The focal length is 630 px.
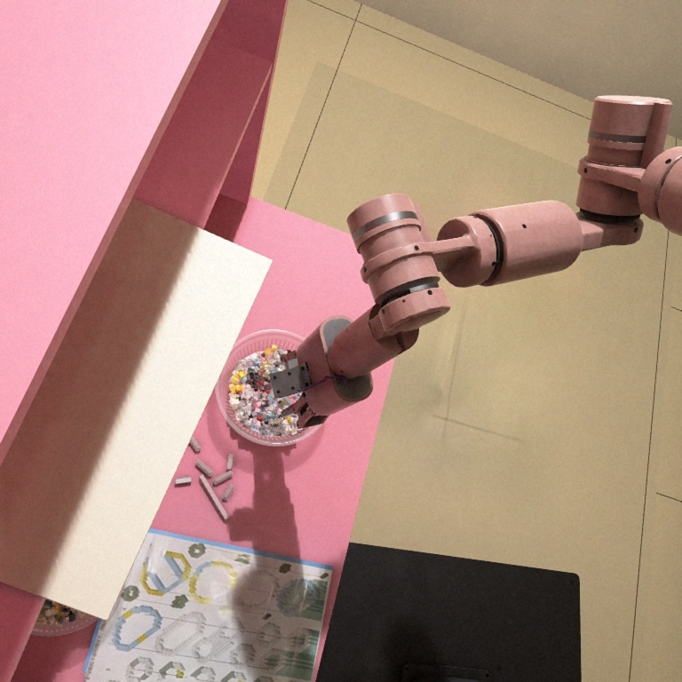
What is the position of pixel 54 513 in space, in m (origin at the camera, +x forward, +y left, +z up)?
(0.500, 0.226, -0.136)

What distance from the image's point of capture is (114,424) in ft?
1.75

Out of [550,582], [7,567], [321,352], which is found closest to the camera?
[7,567]

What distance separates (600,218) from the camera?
612 mm

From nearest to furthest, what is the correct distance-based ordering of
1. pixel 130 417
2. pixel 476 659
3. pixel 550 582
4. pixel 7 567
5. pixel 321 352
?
pixel 7 567
pixel 130 417
pixel 321 352
pixel 476 659
pixel 550 582

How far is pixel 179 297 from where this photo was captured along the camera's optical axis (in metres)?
0.58

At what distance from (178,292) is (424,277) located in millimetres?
233

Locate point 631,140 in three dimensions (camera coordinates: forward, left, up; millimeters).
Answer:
(566, -259, 179)

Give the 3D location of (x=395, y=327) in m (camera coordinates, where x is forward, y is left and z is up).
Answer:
(0.501, -0.043, 0.011)

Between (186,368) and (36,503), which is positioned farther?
(186,368)

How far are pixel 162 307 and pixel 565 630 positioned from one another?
110.1cm

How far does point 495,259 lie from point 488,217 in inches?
1.53

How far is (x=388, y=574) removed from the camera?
1.22 metres

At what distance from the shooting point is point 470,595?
124.2 cm

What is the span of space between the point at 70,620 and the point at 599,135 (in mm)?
736

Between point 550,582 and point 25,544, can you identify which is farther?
point 550,582

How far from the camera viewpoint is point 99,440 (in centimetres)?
52.5

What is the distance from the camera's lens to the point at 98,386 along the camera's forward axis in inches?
21.22

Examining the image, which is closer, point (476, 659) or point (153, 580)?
point (153, 580)

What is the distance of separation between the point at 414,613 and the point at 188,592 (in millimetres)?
578

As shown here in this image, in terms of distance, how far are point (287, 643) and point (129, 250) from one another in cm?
51.4

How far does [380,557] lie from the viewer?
48.24 inches

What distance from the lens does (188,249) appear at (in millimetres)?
599
